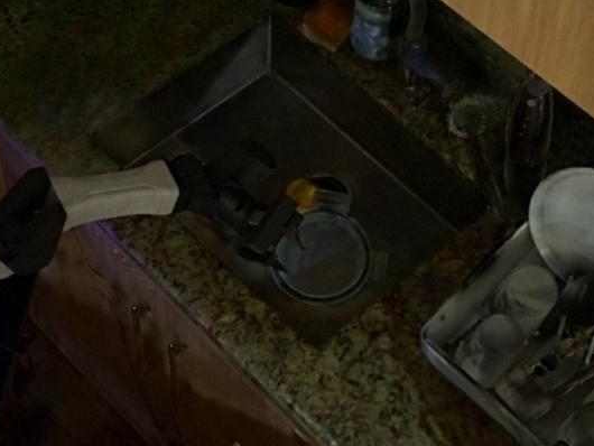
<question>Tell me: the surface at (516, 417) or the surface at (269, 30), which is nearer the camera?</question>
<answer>The surface at (516, 417).</answer>
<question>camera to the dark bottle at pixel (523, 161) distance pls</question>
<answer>2.53 metres.</answer>
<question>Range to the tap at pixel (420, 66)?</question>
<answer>2.67 metres.</answer>
